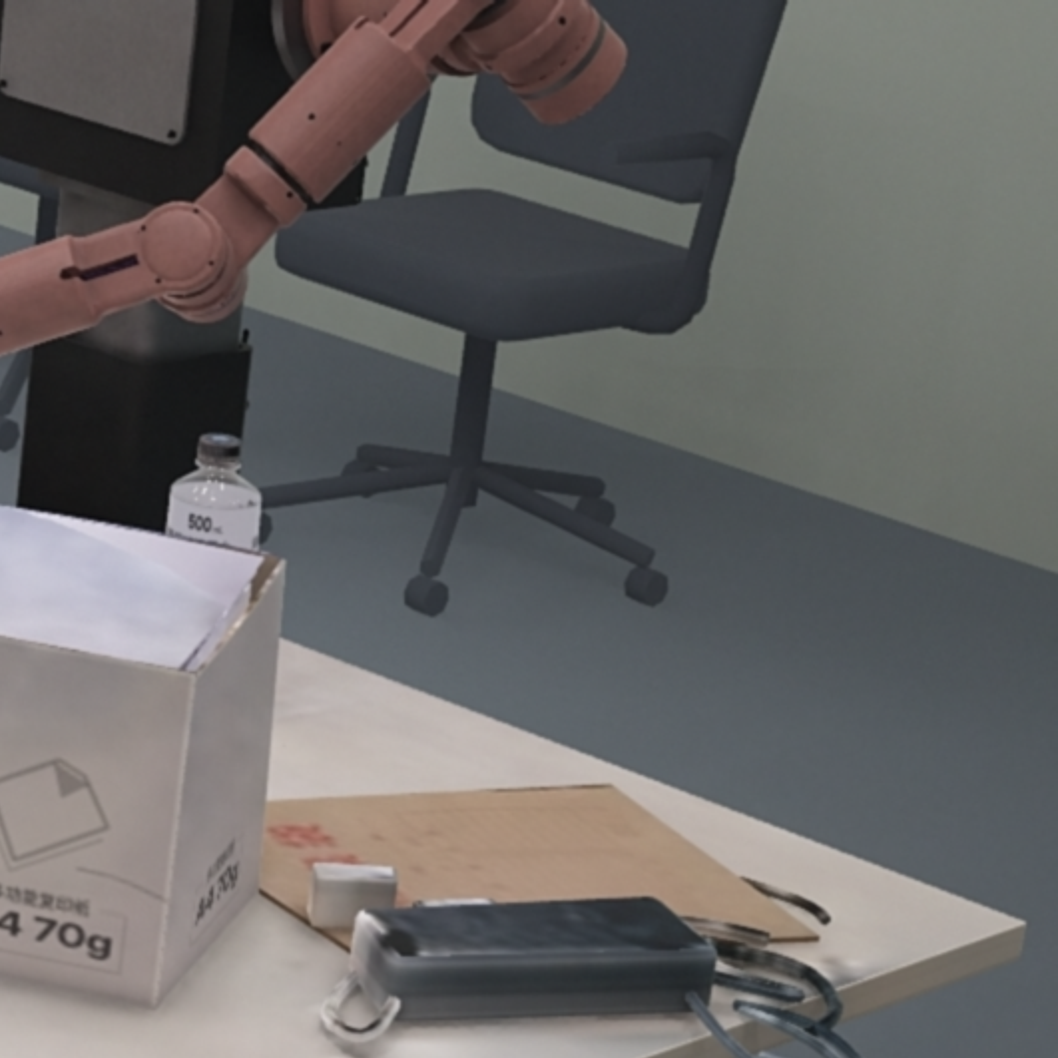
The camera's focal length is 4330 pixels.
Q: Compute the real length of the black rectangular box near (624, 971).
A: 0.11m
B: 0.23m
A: B: 0.23m
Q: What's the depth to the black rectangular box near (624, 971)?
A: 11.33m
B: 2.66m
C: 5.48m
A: B: 2.66m
